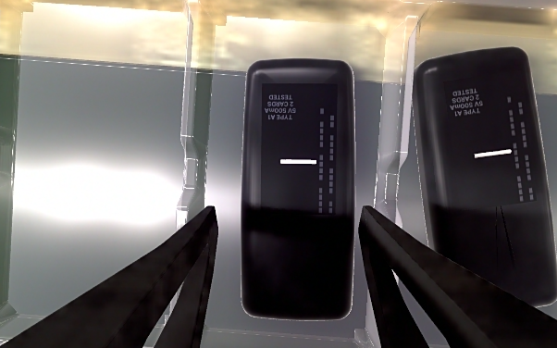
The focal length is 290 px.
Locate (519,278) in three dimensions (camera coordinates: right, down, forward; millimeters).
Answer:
(96, 42, 117)

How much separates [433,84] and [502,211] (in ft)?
0.189

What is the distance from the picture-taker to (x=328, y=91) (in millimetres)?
114

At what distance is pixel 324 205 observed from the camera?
0.383 ft

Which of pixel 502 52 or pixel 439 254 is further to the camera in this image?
pixel 502 52

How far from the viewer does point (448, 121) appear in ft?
0.378

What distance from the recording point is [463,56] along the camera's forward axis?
11.5 centimetres

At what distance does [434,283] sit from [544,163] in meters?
0.093

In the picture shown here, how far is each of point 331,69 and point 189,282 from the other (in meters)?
0.095

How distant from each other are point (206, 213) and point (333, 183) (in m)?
0.050

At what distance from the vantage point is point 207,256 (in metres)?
0.106

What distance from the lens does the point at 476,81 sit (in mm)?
113

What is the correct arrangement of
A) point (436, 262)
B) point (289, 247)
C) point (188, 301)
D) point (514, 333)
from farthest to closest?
point (289, 247) > point (188, 301) > point (436, 262) > point (514, 333)

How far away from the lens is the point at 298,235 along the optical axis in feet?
0.387

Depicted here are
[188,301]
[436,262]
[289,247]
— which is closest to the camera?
[436,262]

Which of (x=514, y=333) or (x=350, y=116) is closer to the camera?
(x=514, y=333)

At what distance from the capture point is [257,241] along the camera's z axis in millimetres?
119

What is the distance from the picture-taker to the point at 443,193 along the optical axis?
0.387 ft

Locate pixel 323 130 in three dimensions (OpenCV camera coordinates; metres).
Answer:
(0.018, -0.017, 0.115)

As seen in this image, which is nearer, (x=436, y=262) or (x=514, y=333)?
(x=514, y=333)

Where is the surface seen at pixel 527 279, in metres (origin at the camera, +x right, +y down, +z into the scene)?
(0.100, 0.042, 0.117)

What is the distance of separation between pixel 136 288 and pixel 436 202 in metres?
0.112
